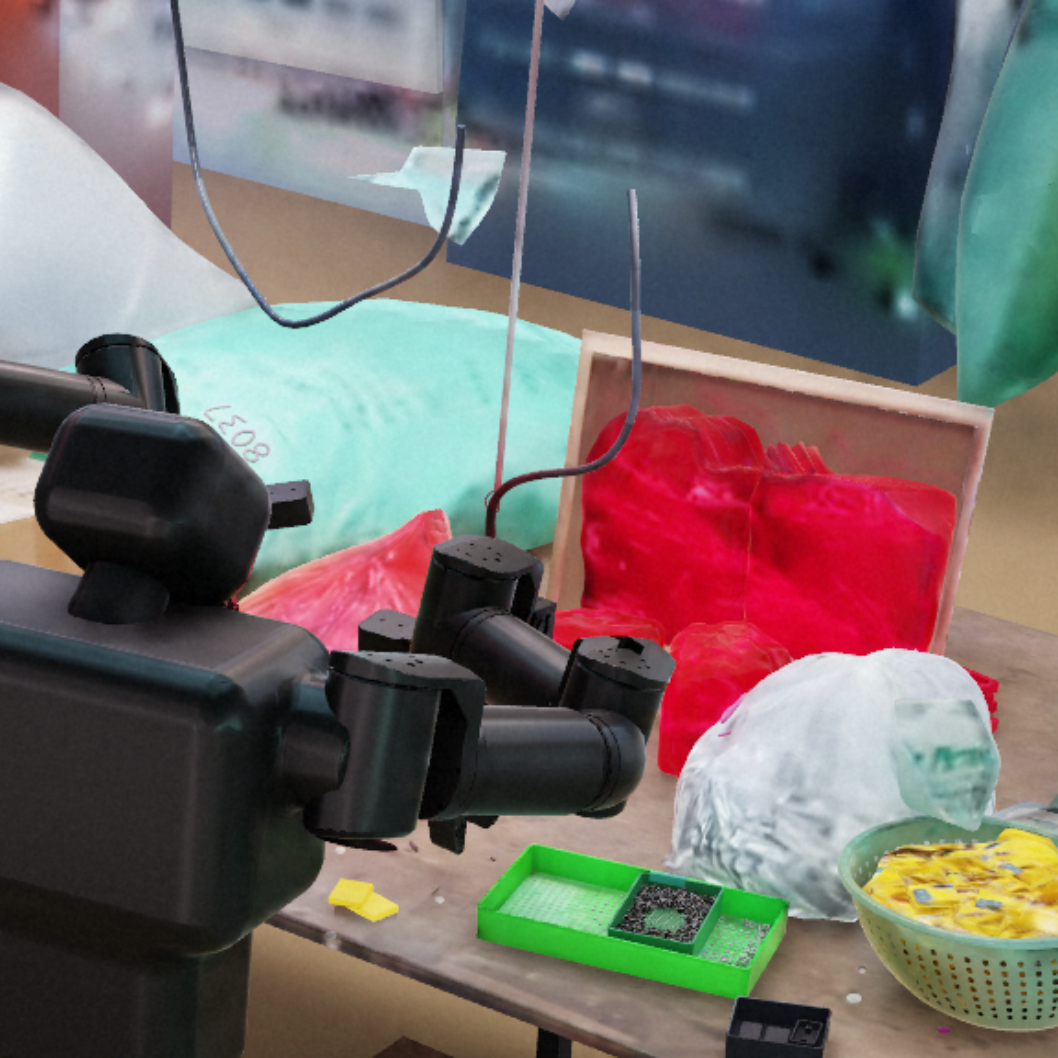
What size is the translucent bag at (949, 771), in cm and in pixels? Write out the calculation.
True size ≈ 11.3 cm
Opposite edges: (946, 698), (952, 824)
Apparent size = √((952 - 946)² + (824 - 698)²) = 126 px
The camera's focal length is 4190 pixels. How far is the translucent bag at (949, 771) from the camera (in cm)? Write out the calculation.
Distance from the camera = focal length × true size / apparent size = 4190 × 11.3 / 126 = 375.8 cm
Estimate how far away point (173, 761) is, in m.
3.094
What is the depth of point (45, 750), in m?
3.147
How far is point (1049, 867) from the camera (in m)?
3.693
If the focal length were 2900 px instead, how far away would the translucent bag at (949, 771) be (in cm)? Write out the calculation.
Distance from the camera = focal length × true size / apparent size = 2900 × 11.3 / 126 = 260.1 cm
